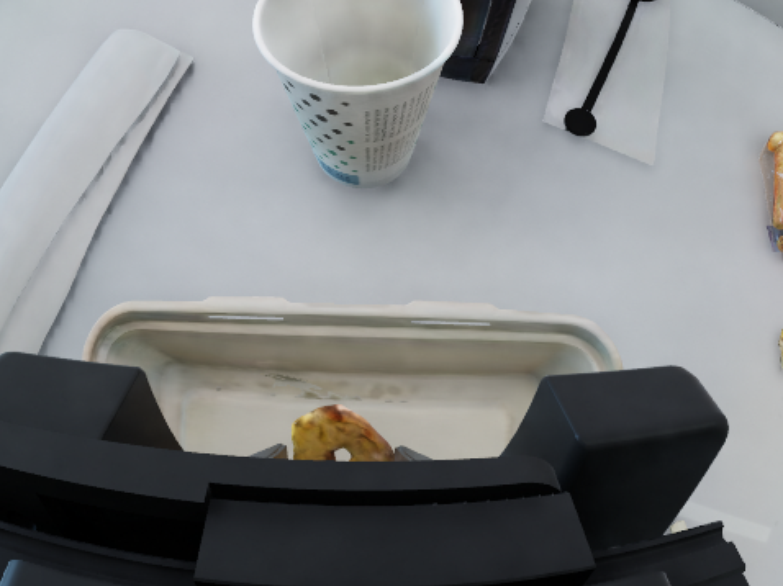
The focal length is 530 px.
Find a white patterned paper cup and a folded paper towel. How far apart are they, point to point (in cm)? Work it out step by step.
White patterned paper cup: pixel (372, 54), depth ≈ 28.7 cm
Folded paper towel: pixel (94, 123), depth ≈ 30.4 cm
Gap in the image plane ≈ 18.3 cm
Depth gap = 30.4 − 28.7 = 1.7 cm
Total distance = √(gap in the image plane² + depth gap²) = √(18.3² + 1.7²) = 18.4 cm
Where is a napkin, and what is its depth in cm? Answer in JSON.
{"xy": [593, 36], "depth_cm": 34.8}
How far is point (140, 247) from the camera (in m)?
0.293
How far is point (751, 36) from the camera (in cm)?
35.9
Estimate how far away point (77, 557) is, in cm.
3.4
